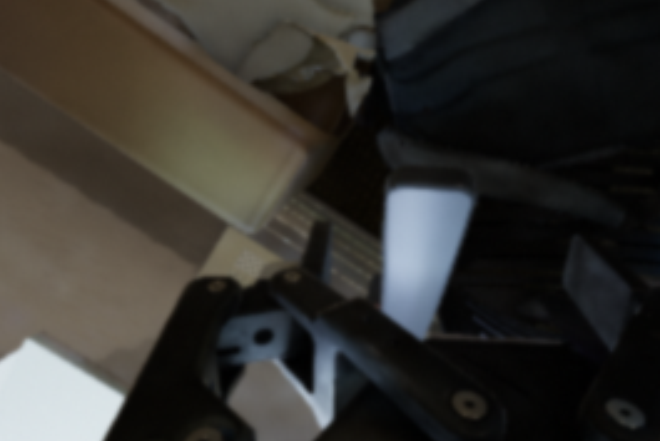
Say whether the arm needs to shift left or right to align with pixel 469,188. right
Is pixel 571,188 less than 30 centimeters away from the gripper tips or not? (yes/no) No
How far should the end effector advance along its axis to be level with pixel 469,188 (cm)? 7.7
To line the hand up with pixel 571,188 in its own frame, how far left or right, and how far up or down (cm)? right 20.2, down 9.4
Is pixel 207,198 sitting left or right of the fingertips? left
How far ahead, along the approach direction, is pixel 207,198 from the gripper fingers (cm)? 21.2
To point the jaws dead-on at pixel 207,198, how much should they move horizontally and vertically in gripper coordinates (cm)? left 17.9, down 6.8
